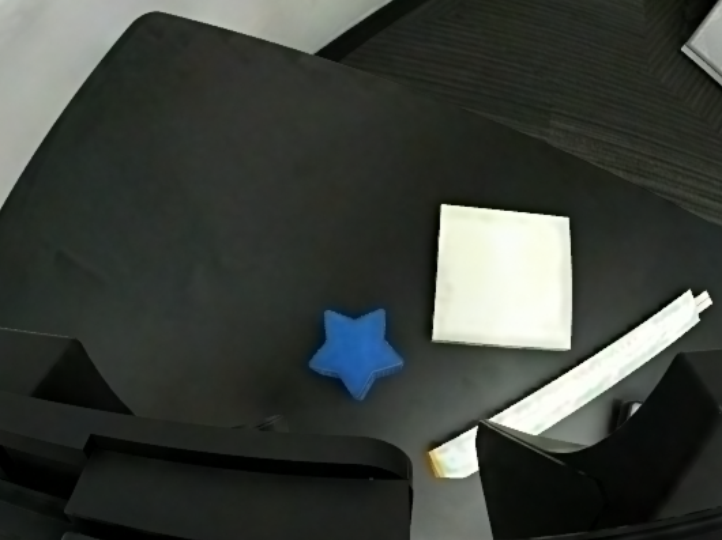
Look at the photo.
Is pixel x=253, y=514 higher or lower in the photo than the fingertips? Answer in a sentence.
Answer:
Pixel x=253, y=514 is lower in the photo.
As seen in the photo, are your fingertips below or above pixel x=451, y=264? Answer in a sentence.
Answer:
In the photo, the fingertips are below pixel x=451, y=264.
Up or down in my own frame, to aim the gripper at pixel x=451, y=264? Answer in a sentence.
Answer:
In the tool frame, pointing straight at pixel x=451, y=264 requires the gripper to move down.
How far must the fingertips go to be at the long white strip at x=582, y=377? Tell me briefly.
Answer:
roughly 14.6 cm
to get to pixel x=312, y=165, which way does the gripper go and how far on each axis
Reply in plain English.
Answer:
To get to pixel x=312, y=165: 4.7 cm left, 2.7 cm up and 17.9 cm forward.
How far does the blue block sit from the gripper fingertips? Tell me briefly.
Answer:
Close to 7.6 cm.
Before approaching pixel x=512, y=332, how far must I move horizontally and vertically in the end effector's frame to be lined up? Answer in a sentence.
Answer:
In the tool frame, pointing the fingers straight at pixel x=512, y=332 calls for a shift of 6.8 cm right and 3.8 cm down.
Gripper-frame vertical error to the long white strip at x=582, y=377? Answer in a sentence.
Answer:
The up/down offset of the long white strip at x=582, y=377 from the tool axis, in gripper coordinates, is 5.8 cm down.
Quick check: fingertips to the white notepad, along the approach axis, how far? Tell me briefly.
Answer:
12.4 cm more.
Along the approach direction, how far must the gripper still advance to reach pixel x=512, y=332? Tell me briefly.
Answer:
9.8 cm from the fingertips.
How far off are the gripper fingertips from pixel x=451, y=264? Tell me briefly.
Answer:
12.9 cm in a straight line.
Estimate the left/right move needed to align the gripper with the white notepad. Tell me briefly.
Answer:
Just about 5.3 cm right.
